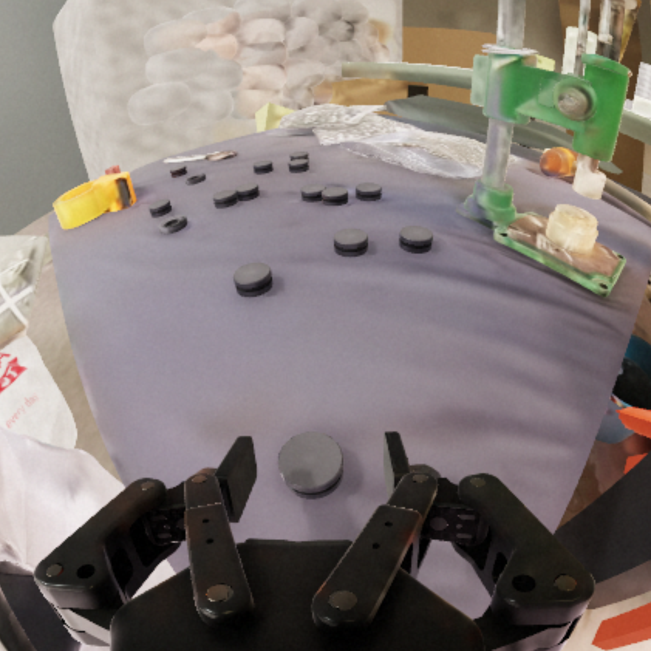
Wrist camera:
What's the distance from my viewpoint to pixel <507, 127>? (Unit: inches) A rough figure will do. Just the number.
13

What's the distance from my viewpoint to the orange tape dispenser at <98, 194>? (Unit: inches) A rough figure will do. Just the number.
21

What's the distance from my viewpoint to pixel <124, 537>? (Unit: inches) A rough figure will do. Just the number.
3

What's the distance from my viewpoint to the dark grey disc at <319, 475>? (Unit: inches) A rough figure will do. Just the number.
7

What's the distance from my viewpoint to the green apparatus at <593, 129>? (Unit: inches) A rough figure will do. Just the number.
10

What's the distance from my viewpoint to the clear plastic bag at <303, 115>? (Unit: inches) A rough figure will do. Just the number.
32

